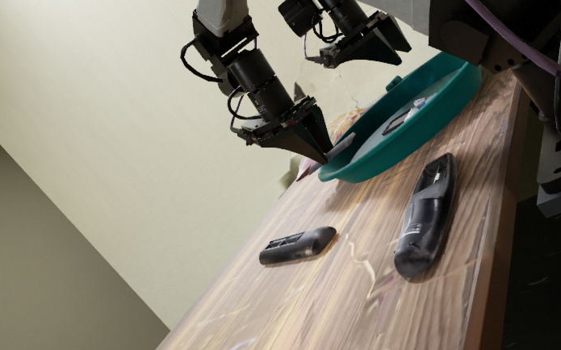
Q1. Which lies at the greater depth: the spot at (437, 197) or the spot at (345, 44)? Answer in a sentence.
A1. Comparing the spot at (345, 44) and the spot at (437, 197), the more distant object is the spot at (345, 44).

Q2. Quick sanity check: the spot at (296, 120) more than 40 cm out from the camera? Write 1 for yes and 0 for no.
A2. 1

Q3. depth from camera for the black remote at pixel (416, 217)
Answer in a sentence.
A3. In this image, the depth of the black remote at pixel (416, 217) is roughly 43.2 cm.

Q4. Estimate the real-world distance between the spot at (219, 35) and the black remote at pixel (416, 217). Answer in a sentence.
A4. The distance of the spot at (219, 35) from the black remote at pixel (416, 217) is about 41.6 cm.

Q5. Need depth of the spot at (219, 35) from the camera. Answer in a sentence.
A5. From the lens, the spot at (219, 35) is about 69.9 cm away.

Q6. Tell me the distance from the viewpoint to the spot at (408, 20). Answer in a sentence.
A6. The spot at (408, 20) is at a depth of 40.0 cm.

